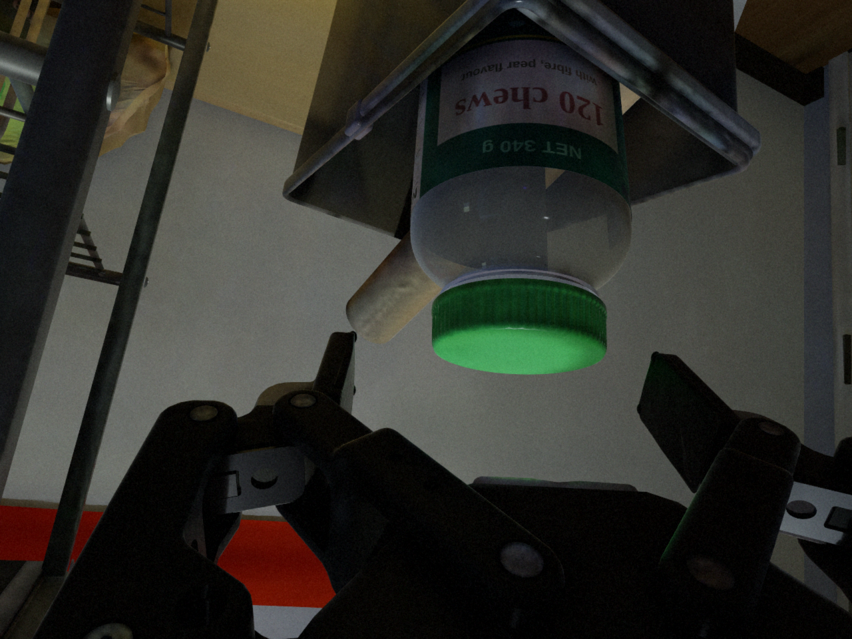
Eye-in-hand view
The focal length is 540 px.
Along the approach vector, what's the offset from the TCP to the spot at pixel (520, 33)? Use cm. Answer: Roughly 6.2 cm
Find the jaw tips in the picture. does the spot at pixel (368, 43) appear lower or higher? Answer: Higher
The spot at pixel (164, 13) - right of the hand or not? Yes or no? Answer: No
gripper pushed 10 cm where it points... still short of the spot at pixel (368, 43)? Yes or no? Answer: Yes
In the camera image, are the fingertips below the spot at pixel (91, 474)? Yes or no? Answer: No
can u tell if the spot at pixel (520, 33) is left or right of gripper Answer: Right
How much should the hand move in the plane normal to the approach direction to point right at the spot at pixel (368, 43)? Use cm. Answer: 4.9 cm to the left; 10.0 cm up
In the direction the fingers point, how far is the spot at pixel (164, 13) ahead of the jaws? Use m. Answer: Roughly 0.295 m
